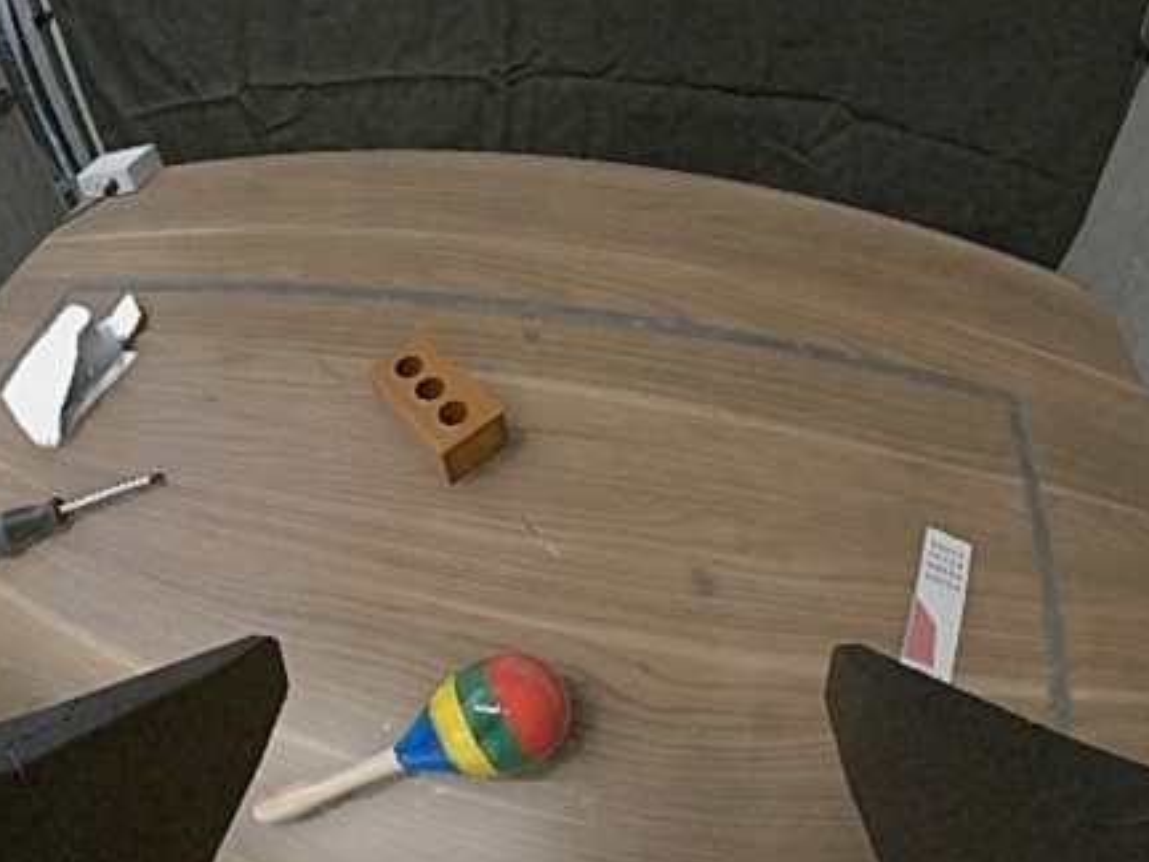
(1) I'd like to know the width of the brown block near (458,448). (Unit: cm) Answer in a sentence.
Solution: The physical width of the brown block near (458,448) comes out to 5.6 cm.
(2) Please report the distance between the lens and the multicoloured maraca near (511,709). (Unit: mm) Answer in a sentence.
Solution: The distance from the camera to the multicoloured maraca near (511,709) is 268 mm.
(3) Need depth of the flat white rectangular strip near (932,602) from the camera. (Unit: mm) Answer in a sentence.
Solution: The flat white rectangular strip near (932,602) is at a depth of 359 mm.
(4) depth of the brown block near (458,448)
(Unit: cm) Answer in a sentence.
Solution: From the viewpoint of this photo, the brown block near (458,448) is 37.5 cm away.
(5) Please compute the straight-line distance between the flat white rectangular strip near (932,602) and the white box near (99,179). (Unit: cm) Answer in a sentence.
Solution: distance from the flat white rectangular strip near (932,602) to the white box near (99,179) is roughly 113.0 cm
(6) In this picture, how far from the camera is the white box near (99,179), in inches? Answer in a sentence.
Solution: The z-distance from the camera to the white box near (99,179) is 24.0 in.
